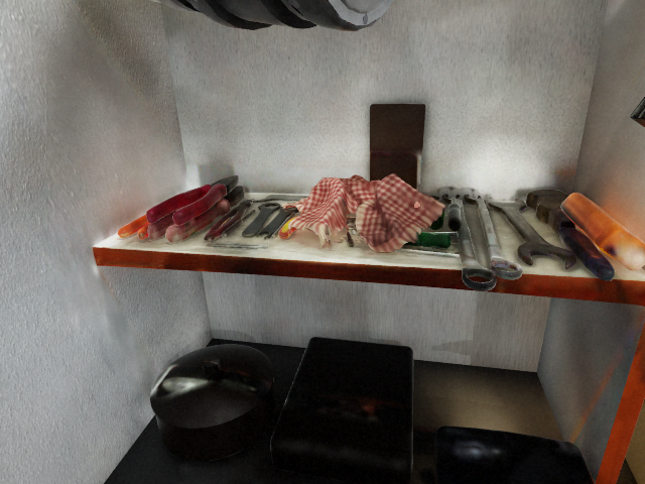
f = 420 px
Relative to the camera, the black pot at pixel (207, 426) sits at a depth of 61cm.
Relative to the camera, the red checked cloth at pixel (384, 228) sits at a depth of 54cm.
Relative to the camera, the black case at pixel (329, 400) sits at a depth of 67cm.
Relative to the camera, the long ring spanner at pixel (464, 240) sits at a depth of 53cm.
